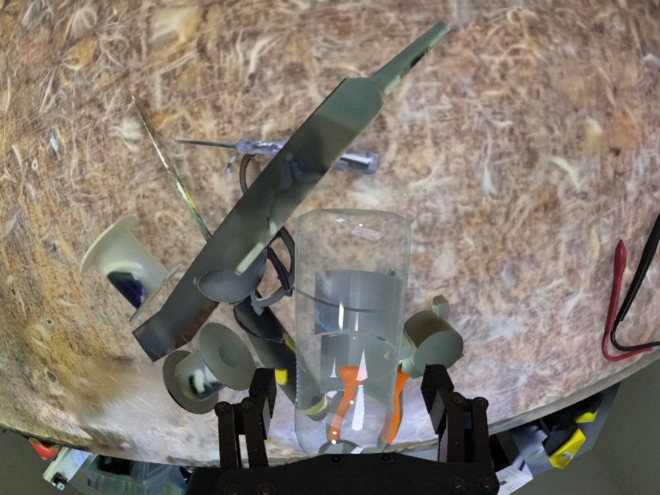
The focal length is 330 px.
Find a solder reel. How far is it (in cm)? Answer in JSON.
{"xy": [186, 369], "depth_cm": 20.0}
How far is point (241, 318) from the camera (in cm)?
20.5
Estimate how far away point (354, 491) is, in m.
0.081
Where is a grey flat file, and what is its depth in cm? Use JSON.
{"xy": [185, 309], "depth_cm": 20.3}
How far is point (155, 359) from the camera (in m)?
0.223
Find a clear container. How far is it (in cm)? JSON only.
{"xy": [370, 270], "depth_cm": 14.8}
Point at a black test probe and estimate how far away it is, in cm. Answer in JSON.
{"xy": [639, 274], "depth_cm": 21.1}
